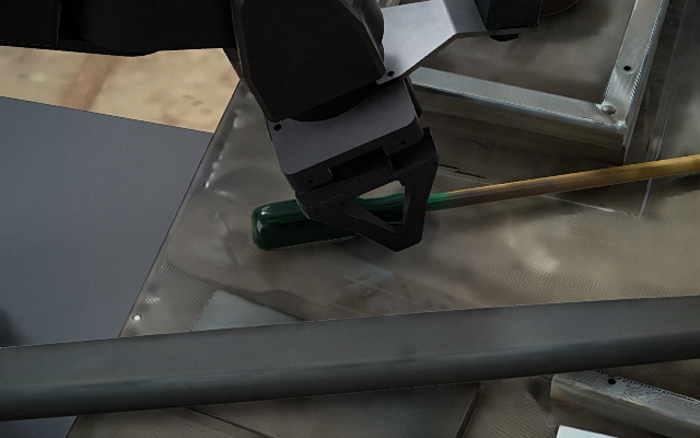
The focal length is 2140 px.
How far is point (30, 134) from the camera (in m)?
1.96
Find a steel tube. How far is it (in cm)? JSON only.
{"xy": [679, 407], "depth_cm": 96.8}
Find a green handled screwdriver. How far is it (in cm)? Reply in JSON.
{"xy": [653, 170], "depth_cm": 107.9}
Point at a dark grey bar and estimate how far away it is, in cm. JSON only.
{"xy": [63, 387], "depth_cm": 95.9}
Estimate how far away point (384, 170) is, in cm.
96.8
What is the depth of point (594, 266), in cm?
104.9
